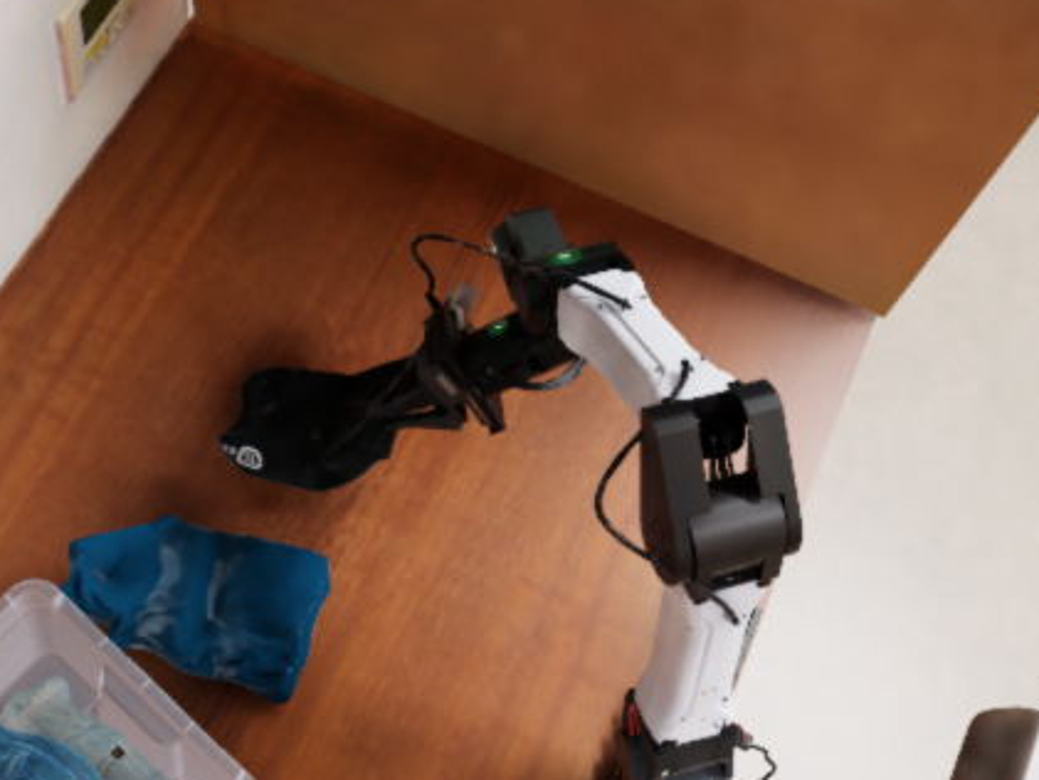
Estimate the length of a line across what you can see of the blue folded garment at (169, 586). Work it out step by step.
Physical size ≈ 22.5 cm
Endpoints: (69, 554), (313, 633)
Size in pixels = √((313 - 69)² + (633 - 554)²) = 256 px
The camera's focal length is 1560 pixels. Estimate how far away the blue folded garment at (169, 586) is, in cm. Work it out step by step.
Distance from the camera = focal length × physical size / size in pixels = 1560 × 22.5 / 256 = 137.1 cm
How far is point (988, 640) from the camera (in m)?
2.216
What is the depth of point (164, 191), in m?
1.638
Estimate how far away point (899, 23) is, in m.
1.267
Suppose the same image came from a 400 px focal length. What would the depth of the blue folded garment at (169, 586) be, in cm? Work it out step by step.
Distance from the camera = focal length × physical size / size in pixels = 400 × 22.5 / 256 = 35.2 cm
